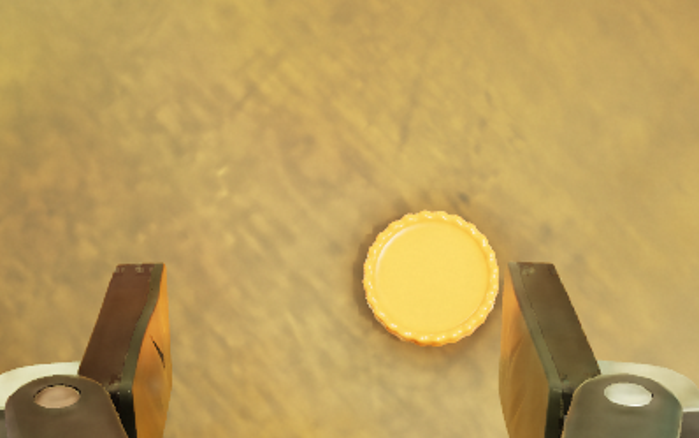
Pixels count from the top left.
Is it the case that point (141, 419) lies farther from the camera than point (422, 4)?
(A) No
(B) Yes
A
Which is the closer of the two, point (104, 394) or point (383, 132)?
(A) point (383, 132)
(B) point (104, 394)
B
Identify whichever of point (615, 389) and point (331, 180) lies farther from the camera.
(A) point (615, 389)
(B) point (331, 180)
B
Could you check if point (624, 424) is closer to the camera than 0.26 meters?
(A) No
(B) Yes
B
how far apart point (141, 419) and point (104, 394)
0.016 meters
